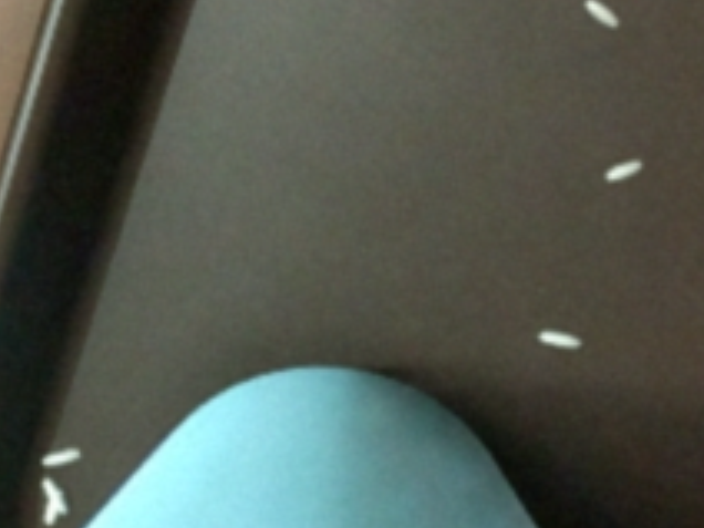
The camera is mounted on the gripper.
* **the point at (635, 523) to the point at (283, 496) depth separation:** 76 millimeters
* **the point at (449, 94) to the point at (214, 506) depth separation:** 63 millimeters
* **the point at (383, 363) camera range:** 178 millimeters
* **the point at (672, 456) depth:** 182 millimeters
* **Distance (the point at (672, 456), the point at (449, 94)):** 65 millimeters
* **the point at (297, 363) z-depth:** 178 millimeters
